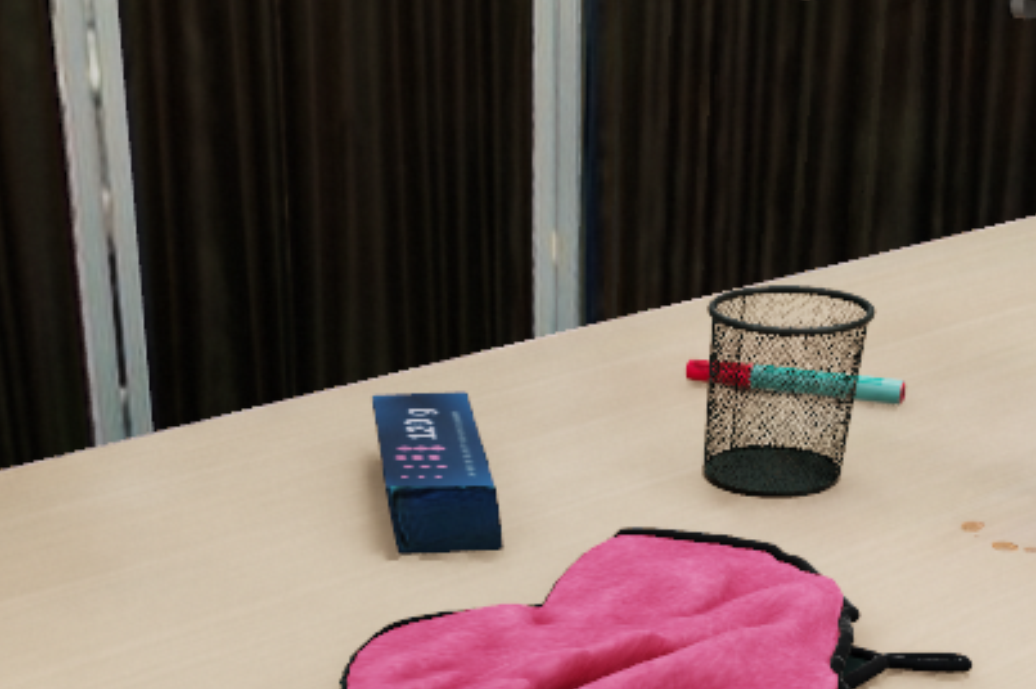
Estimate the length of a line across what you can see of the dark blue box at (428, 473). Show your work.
True size: about 5.7 cm
Endpoints: (384, 480), (487, 464)
Size in pixels = sqrt((487 - 384)^2 + (480 - 464)^2) = 104 px
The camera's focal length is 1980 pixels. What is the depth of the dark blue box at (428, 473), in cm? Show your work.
Distance from the camera = focal length * true size / size in pixels = 1980 * 5.7 / 104 = 108.5 cm
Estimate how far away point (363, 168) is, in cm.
170.2
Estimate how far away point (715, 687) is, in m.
0.859
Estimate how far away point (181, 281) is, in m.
1.592
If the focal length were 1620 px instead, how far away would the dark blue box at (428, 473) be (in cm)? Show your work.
Distance from the camera = focal length * true size / size in pixels = 1620 * 5.7 / 104 = 88.8 cm
